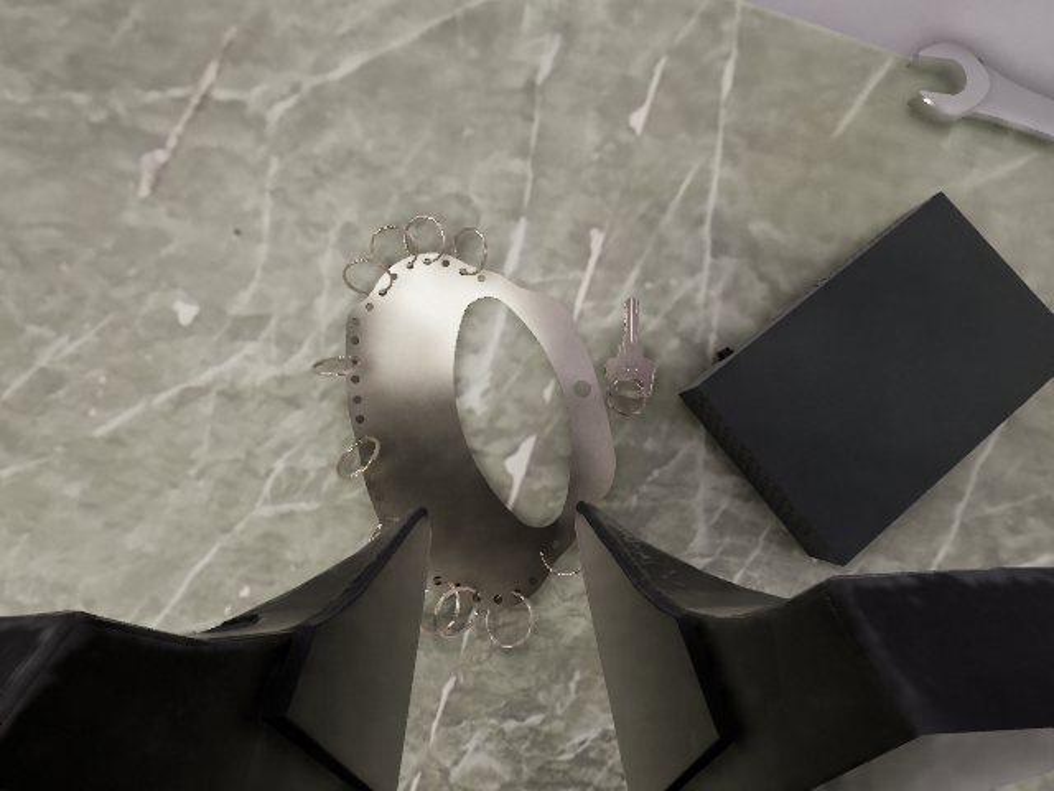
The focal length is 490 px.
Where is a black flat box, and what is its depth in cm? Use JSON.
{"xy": [913, 366], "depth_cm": 22.2}
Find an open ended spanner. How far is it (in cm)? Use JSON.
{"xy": [1020, 109], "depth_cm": 26.6}
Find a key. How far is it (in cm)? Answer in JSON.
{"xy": [628, 366], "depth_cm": 23.9}
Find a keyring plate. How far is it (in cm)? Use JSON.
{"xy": [466, 541], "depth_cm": 22.3}
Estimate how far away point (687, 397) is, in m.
0.23
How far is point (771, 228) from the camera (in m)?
0.26
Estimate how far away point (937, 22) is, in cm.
26.4
